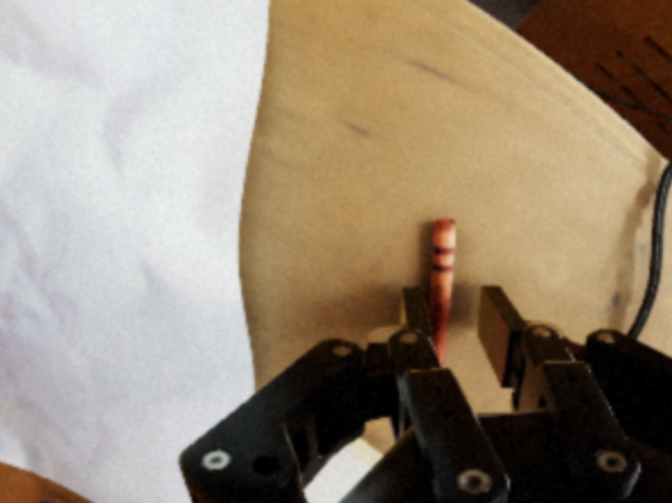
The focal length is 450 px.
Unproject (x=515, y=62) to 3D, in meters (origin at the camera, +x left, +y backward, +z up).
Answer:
(-0.064, -0.146, 0.069)

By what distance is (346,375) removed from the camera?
110 millimetres

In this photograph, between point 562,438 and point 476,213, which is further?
point 476,213

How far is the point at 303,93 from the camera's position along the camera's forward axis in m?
0.151

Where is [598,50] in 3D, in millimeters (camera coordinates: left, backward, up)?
(-233, -330, 182)

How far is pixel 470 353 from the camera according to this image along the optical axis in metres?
0.176

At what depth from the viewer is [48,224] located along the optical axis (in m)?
0.165

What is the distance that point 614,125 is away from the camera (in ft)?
0.492

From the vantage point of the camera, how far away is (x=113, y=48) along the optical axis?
0.471ft

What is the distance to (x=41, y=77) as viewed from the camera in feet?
0.484

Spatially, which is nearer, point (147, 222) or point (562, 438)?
point (562, 438)

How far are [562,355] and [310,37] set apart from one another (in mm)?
129

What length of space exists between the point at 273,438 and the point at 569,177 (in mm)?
139

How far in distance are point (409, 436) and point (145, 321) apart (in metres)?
0.132

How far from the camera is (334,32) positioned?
0.144m

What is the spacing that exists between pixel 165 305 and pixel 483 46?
15.5 centimetres

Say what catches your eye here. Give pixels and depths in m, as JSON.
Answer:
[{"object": "orange crayon", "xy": [438, 307], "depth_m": 0.163}]

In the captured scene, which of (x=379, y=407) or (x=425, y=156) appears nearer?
(x=379, y=407)
